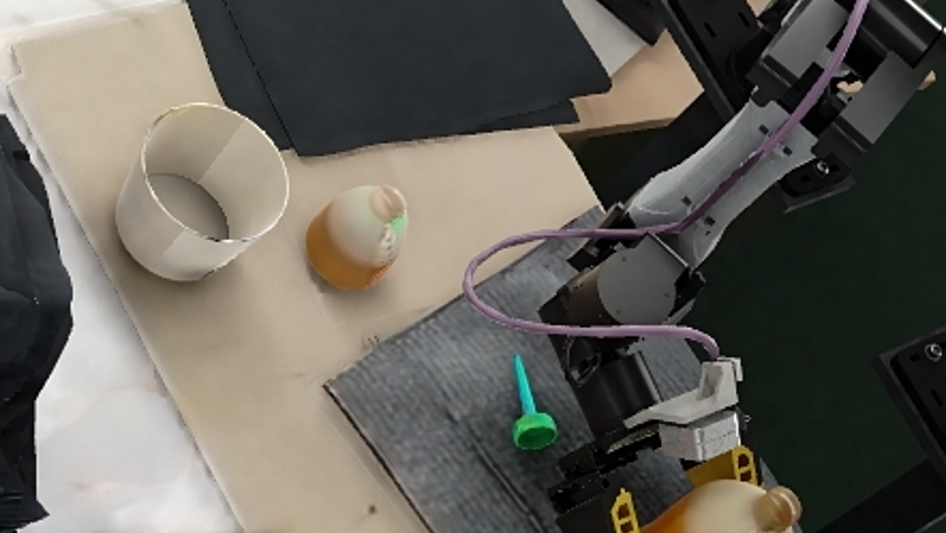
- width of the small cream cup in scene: 0.13 m
